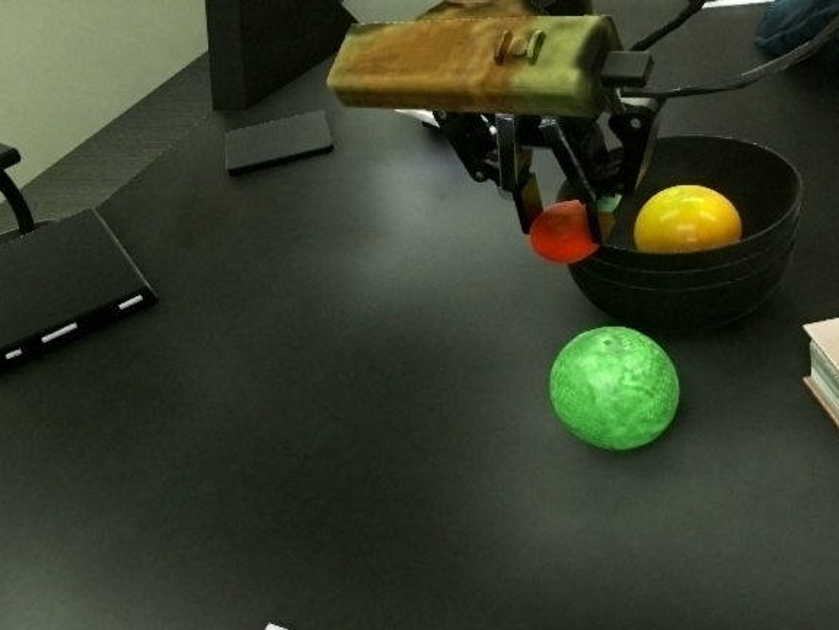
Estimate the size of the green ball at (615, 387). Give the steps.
Physical size: about 7.9 cm
Endpoints: (552, 403), (675, 373)
Size in the image = sqrt((675 - 552)^2 + (403 - 373)^2) = 127 px
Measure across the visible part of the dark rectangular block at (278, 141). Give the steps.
Physical size: about 14.3 cm
Endpoints: (225, 155), (329, 129)
Size in the image = sqrt((329 - 225)^2 + (155 - 129)^2) = 107 px
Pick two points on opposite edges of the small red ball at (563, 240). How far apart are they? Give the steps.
Physical size: about 3.9 cm
Endpoints: (551, 205), (571, 262)
Size in the image = sqrt((571 - 551)^2 + (262 - 205)^2) = 60 px
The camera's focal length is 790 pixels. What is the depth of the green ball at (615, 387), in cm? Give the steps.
Distance from the camera = focal length * physical size / size in the image = 790 * 7.9 / 127 = 49.1 cm
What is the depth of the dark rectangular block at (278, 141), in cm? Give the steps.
Distance from the camera = focal length * physical size / size in the image = 790 * 14.3 / 107 = 105.6 cm
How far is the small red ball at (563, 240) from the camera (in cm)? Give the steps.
Distance from the camera = focal length * physical size / size in the image = 790 * 3.9 / 60 = 51.4 cm
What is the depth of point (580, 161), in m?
0.454
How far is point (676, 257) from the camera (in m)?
0.520
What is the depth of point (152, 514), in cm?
57.7
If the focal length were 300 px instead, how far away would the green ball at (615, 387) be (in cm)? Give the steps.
Distance from the camera = focal length * physical size / size in the image = 300 * 7.9 / 127 = 18.7 cm
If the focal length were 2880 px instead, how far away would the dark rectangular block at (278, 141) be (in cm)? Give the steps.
Distance from the camera = focal length * physical size / size in the image = 2880 * 14.3 / 107 = 384.9 cm
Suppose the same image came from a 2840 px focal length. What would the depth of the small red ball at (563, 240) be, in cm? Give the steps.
Distance from the camera = focal length * physical size / size in the image = 2840 * 3.9 / 60 = 184.6 cm
